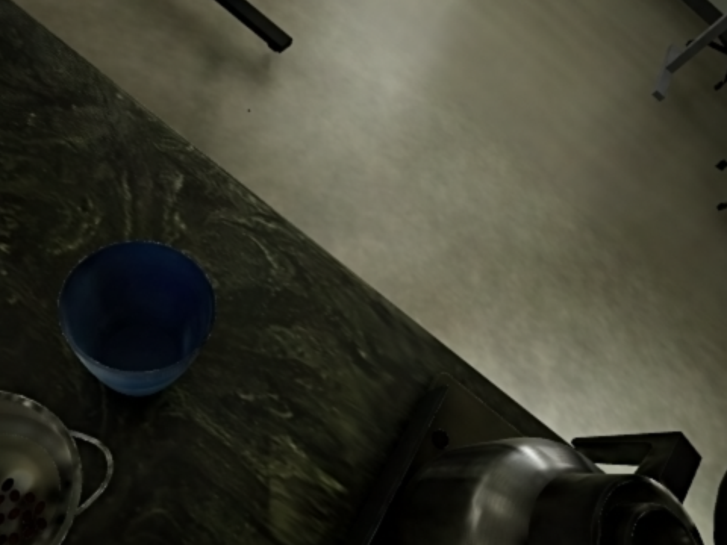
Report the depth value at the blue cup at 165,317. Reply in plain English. The camera depth at the blue cup at 165,317 is 36.7 cm.
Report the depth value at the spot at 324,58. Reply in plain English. The camera depth at the spot at 324,58 is 193.5 cm.
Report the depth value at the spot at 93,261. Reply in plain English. The camera depth at the spot at 93,261 is 28.0 cm.
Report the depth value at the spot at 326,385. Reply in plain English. The camera depth at the spot at 326,385 is 42.6 cm.
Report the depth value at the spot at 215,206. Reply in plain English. The camera depth at the spot at 215,206 is 45.9 cm.
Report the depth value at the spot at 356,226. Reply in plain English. The camera depth at the spot at 356,226 is 163.5 cm.
